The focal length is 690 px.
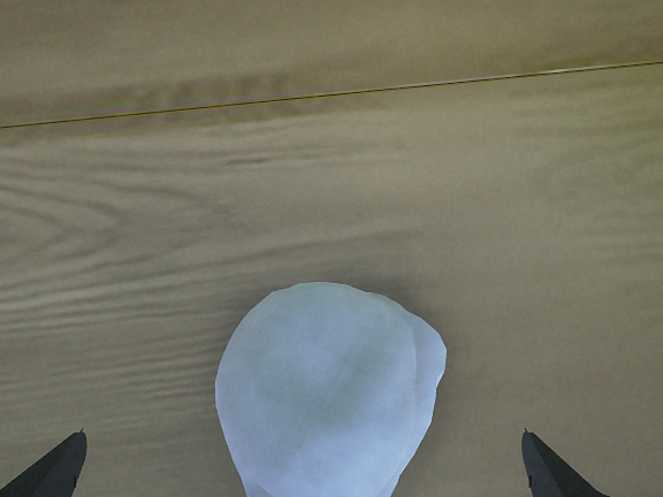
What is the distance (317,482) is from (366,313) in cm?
5.2

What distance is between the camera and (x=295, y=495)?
194mm

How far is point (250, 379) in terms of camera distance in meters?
0.205

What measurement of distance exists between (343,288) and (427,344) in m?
0.040

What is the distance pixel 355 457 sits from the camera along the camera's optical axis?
7.57 inches

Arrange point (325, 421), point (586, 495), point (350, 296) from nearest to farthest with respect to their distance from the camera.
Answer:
1. point (586, 495)
2. point (325, 421)
3. point (350, 296)

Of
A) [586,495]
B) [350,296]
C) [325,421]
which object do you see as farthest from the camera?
[350,296]

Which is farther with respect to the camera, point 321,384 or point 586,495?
point 321,384

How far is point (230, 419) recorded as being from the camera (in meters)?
0.207

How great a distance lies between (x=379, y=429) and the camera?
0.195 meters

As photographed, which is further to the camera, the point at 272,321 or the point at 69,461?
the point at 272,321

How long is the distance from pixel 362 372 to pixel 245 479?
0.054 metres

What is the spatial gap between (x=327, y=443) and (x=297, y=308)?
4.2cm

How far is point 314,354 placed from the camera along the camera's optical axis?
20.3 cm

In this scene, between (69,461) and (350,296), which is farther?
(350,296)

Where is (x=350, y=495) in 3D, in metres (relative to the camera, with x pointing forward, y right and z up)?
(0.199, 0.005, -0.071)

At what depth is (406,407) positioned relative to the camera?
202 mm

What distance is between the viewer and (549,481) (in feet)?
0.470

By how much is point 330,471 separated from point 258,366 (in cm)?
3.7

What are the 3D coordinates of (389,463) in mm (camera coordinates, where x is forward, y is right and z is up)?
(202, 17, -63)

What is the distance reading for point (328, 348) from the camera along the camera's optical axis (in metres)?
0.204

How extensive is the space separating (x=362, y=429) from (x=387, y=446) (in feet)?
0.036

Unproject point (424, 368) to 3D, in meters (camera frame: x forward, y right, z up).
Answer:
(0.231, 0.031, -0.040)
